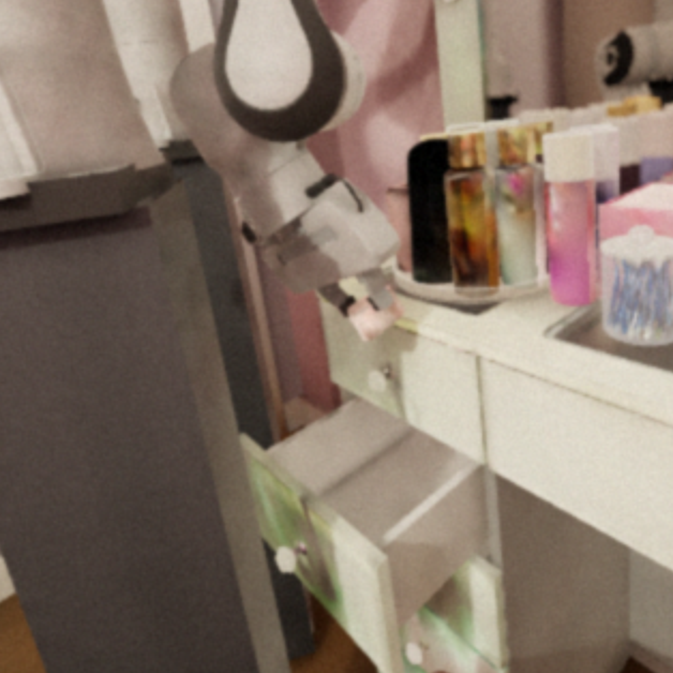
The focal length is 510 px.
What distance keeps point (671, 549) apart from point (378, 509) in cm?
37.0

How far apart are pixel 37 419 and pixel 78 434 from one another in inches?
1.03

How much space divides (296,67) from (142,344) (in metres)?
0.214

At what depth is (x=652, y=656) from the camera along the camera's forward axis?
3.128ft

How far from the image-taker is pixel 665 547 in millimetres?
418

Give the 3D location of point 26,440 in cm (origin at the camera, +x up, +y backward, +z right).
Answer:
(-5.0, -38.1, -19.2)

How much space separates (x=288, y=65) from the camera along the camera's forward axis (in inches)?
12.99

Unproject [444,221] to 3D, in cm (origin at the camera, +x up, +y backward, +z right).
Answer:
(15.2, -57.3, 13.5)

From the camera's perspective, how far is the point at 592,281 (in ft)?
1.662

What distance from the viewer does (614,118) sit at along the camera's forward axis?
0.549 m

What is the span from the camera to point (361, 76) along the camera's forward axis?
0.430 meters

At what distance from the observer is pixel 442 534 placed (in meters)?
0.594

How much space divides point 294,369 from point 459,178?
1280 millimetres

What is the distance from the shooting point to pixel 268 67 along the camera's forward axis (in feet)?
1.090

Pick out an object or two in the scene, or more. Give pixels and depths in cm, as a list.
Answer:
- gold capped bottle (526, 264): 53.9 cm
